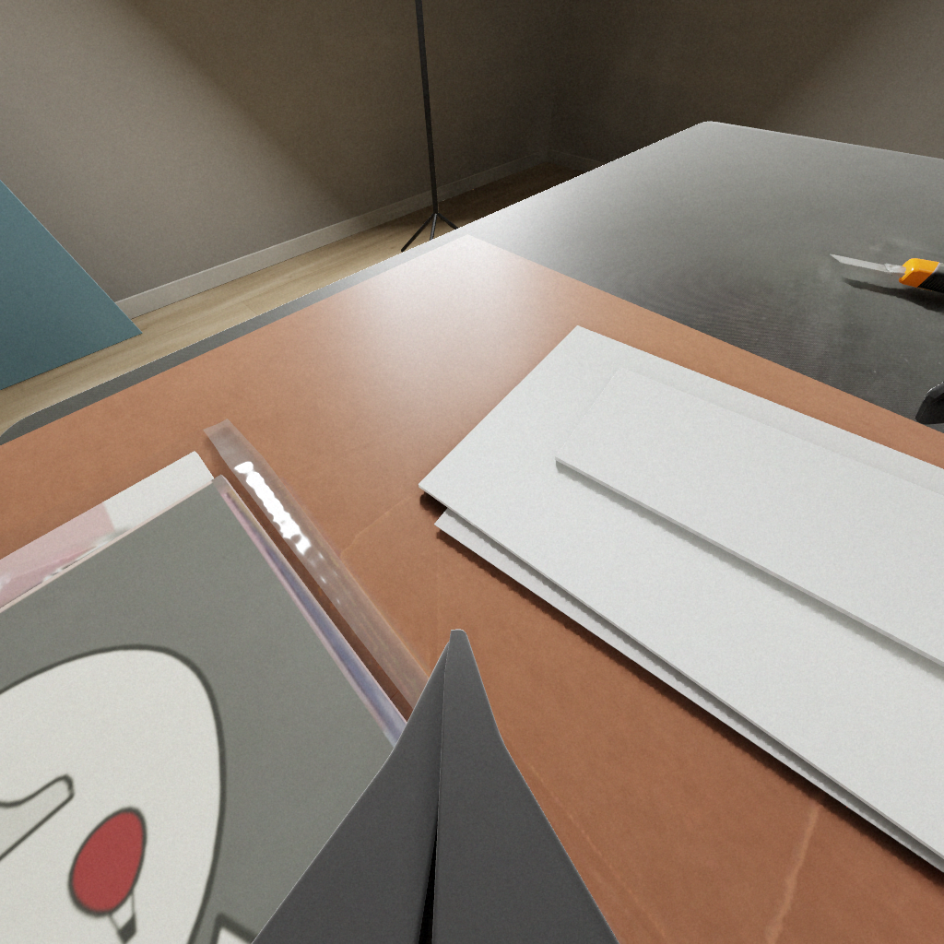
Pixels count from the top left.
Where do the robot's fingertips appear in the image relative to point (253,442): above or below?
Below.
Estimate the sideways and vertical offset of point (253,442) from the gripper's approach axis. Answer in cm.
Left 14.4 centimeters and up 1.5 centimeters.
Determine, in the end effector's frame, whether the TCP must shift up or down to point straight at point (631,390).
Up.
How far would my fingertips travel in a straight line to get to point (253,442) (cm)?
21.2 centimeters.
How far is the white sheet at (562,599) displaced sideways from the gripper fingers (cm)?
Right 4.8 centimeters.
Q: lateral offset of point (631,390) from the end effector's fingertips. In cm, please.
Right 11.6 centimeters.
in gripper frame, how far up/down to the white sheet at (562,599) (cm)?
Down 4.5 centimeters.
